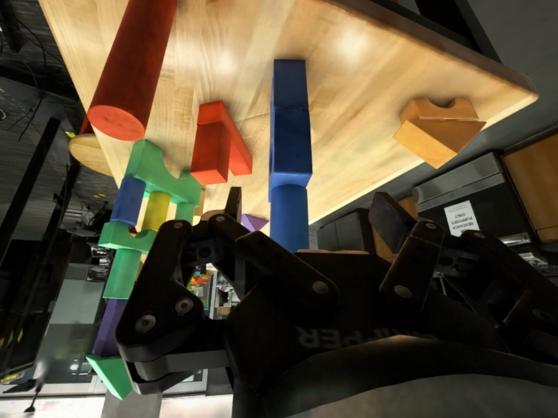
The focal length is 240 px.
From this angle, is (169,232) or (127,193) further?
(127,193)

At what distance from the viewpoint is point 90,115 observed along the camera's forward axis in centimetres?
14.8

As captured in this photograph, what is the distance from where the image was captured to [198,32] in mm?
244

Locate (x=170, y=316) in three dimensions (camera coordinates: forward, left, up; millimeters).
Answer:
(67, 31, -30)

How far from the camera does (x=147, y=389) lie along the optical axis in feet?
0.232

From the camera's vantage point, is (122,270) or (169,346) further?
(122,270)

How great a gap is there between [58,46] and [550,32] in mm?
1944

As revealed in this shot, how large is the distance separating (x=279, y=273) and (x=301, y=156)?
16.4 centimetres

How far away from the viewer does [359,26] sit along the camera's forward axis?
248mm

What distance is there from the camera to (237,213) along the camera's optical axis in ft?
0.412

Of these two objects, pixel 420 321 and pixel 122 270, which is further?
pixel 122 270

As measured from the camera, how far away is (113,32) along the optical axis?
238 mm

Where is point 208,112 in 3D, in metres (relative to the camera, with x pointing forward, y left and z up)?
(0.326, 0.101, 0.137)

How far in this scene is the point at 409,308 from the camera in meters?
0.074

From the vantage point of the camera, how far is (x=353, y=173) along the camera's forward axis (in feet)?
1.750

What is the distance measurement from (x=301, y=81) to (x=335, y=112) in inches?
4.49

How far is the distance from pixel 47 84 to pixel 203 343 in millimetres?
1866

